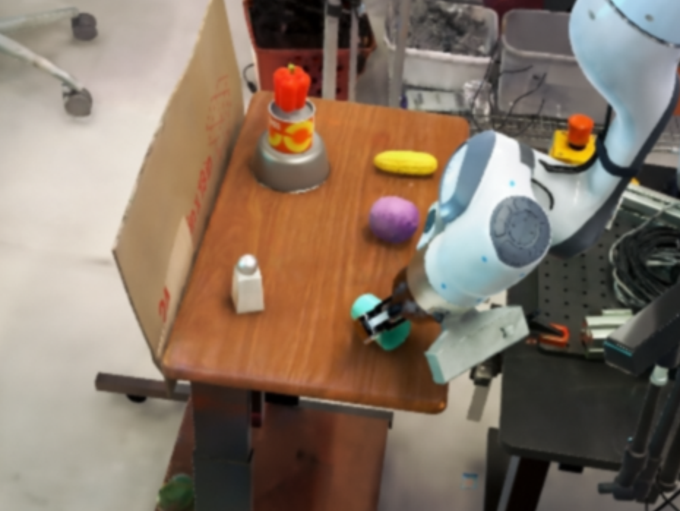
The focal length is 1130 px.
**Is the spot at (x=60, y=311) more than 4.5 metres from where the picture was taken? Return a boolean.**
False

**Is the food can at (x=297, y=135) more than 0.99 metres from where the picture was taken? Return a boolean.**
True

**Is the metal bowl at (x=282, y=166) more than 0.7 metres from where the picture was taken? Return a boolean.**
True

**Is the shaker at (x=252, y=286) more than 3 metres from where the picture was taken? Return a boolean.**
False

